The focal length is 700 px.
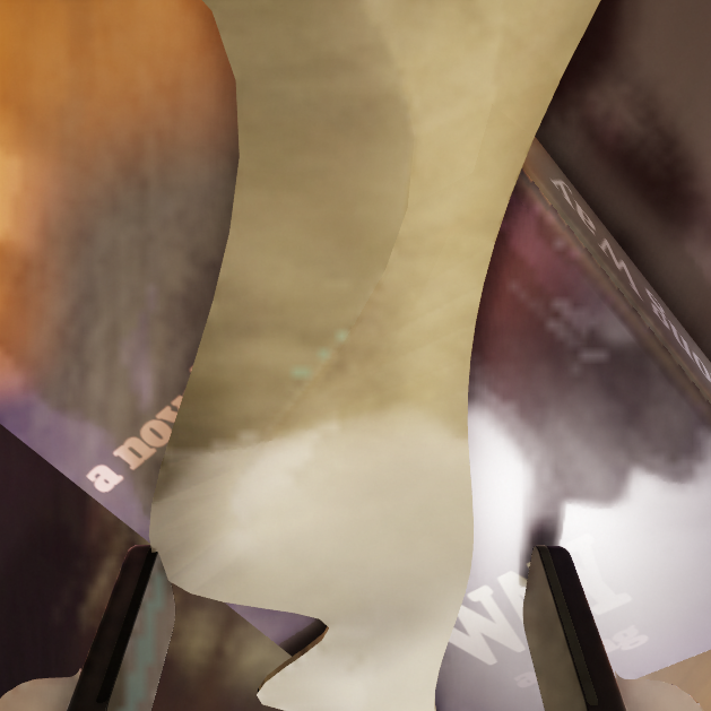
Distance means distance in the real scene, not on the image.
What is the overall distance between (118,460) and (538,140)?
10.3 centimetres

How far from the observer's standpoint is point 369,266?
0.283 feet

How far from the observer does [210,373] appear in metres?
0.099

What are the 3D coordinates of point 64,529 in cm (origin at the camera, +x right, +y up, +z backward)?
(-8.1, -4.9, -19.7)

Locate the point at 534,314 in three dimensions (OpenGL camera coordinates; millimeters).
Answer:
(29, 7, -115)

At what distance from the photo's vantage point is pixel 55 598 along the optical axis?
0.699 ft

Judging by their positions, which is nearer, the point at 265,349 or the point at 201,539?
the point at 265,349

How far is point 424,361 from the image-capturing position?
10.9 centimetres

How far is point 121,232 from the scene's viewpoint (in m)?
0.118

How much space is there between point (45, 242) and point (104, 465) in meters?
0.048

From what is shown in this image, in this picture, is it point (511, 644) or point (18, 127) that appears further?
point (511, 644)

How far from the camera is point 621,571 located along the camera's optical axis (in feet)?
0.459

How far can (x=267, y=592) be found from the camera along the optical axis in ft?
0.478

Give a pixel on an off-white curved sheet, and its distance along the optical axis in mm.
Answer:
(295, 379), 101 mm

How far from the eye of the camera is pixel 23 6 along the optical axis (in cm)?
10.2

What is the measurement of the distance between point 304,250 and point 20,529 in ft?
0.517
